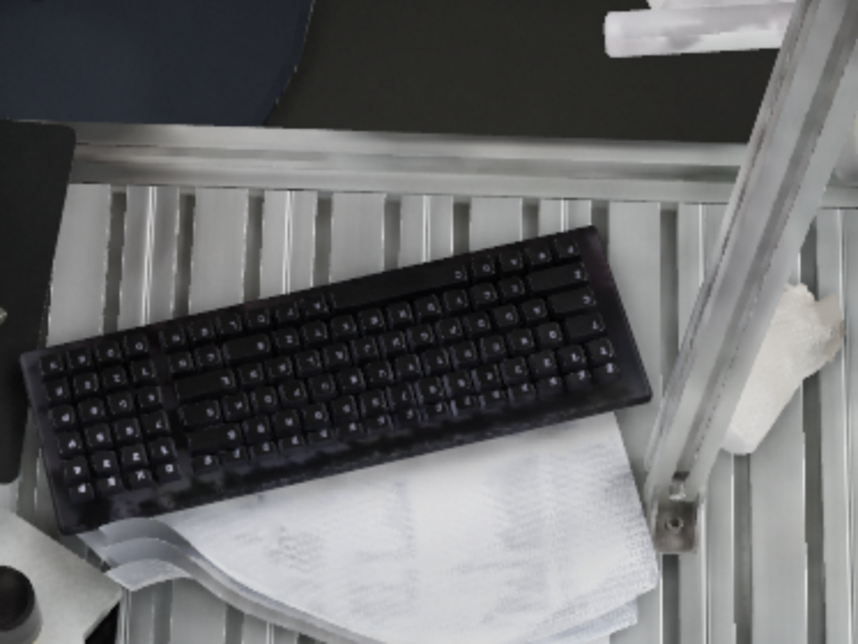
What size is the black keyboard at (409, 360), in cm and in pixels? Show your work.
True size ~ 33.9 cm
Endpoints: (39, 446), (625, 311)
Size in pixels = sqrt((625 - 39)**2 + (446 - 311)**2) = 601 px
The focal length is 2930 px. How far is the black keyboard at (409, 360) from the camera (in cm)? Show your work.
Distance = focal length * true size / size in pixels = 2930 * 33.9 / 601 = 165.3 cm
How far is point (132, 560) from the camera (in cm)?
158.0
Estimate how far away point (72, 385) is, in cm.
164.4
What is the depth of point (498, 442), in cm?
164.4
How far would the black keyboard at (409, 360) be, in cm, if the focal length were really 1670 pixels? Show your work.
Distance = focal length * true size / size in pixels = 1670 * 33.9 / 601 = 94.2 cm
